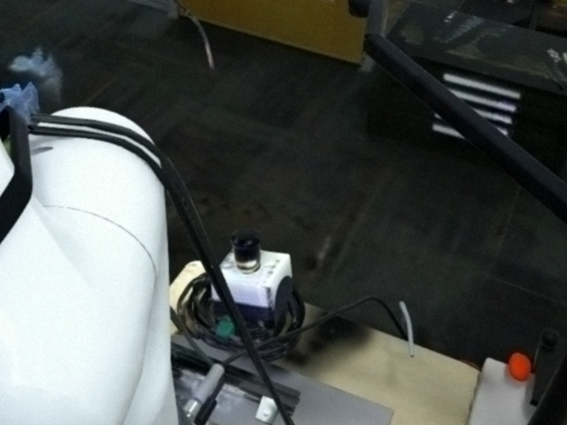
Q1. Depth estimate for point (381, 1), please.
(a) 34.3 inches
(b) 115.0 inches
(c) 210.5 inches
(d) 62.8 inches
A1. (a)

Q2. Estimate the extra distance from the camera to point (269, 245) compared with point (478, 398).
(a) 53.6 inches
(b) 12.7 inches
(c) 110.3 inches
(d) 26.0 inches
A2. (a)

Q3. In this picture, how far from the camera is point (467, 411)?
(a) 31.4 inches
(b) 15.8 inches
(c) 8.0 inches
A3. (a)

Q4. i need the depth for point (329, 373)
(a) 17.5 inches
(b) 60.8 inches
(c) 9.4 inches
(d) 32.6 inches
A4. (d)

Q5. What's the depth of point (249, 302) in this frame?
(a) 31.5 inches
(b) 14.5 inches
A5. (a)

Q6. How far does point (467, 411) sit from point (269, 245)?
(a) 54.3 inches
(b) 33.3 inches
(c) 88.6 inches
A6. (a)

